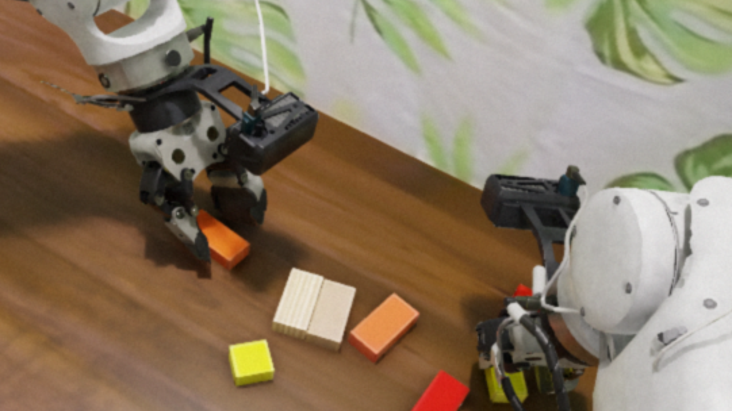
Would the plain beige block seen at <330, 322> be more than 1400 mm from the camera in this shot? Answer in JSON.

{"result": false}

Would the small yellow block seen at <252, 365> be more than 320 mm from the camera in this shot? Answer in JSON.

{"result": true}

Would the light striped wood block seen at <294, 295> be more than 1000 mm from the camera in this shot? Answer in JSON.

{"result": false}

